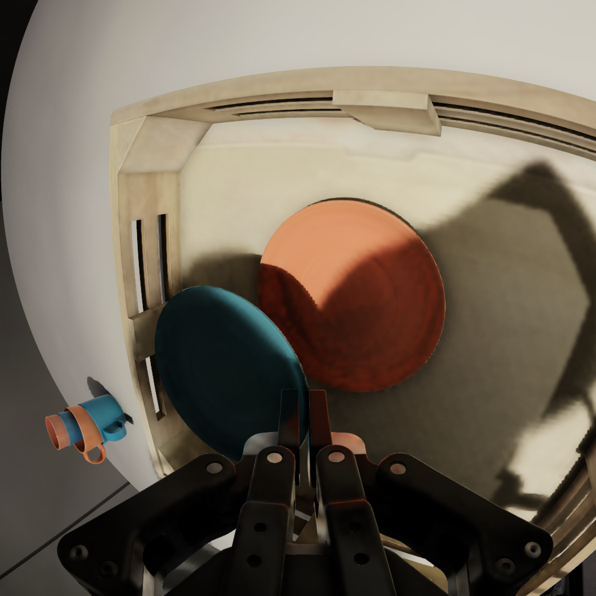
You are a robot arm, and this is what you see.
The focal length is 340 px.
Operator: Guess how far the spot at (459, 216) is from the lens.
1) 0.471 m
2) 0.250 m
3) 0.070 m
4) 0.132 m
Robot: 4)
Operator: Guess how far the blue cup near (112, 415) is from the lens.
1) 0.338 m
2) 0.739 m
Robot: 1)
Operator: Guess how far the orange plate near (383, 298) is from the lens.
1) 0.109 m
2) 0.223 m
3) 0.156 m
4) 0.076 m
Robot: 3)
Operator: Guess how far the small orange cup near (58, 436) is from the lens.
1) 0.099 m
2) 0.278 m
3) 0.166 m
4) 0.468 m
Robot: 2)
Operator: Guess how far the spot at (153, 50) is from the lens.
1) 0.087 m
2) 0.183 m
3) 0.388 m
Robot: 2)
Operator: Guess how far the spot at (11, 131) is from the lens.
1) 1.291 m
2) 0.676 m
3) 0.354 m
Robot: 3)
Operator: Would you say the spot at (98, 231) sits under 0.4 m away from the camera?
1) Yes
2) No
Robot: 1)
